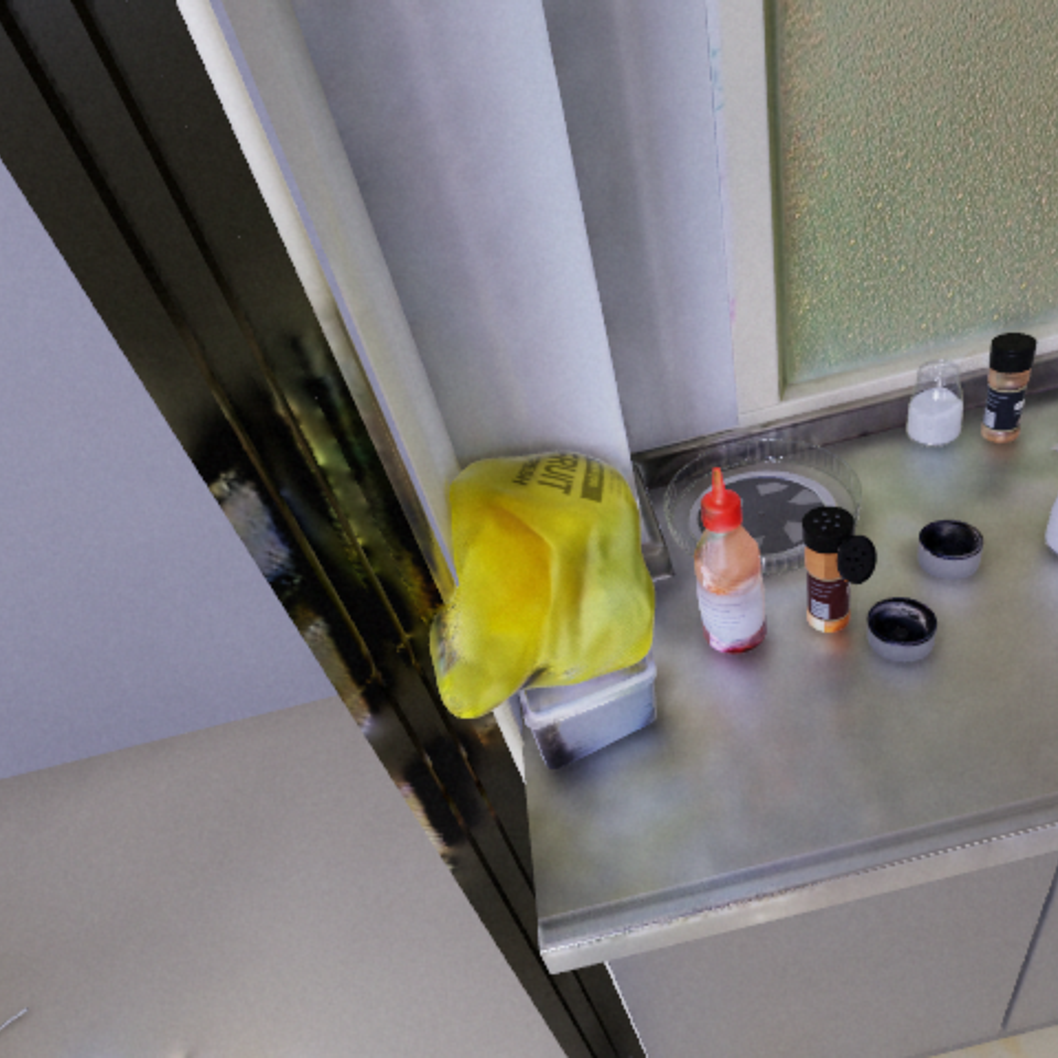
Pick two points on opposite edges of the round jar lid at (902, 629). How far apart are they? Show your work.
Actual span ~ 5.6 cm
Edge pixels: (866, 629), (936, 629)
Span in the image = 936 - 866 = 70 px
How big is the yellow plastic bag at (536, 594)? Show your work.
Actual span ~ 19.0 cm
Edge pixels: (509, 456), (555, 685)
Span in the image = sqrt((555 - 509)**2 + (685 - 456)**2) = 234 px
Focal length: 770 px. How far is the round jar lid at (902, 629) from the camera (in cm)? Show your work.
Distance from the camera = focal length * actual span / span in the image = 770 * 5.6 / 70 = 61.6 cm
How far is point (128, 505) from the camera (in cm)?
141.8
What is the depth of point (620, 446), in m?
0.691
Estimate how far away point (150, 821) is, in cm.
161.0
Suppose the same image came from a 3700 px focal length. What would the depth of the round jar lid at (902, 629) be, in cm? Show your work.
Distance from the camera = focal length * actual span / span in the image = 3700 * 5.6 / 70 = 296.0 cm
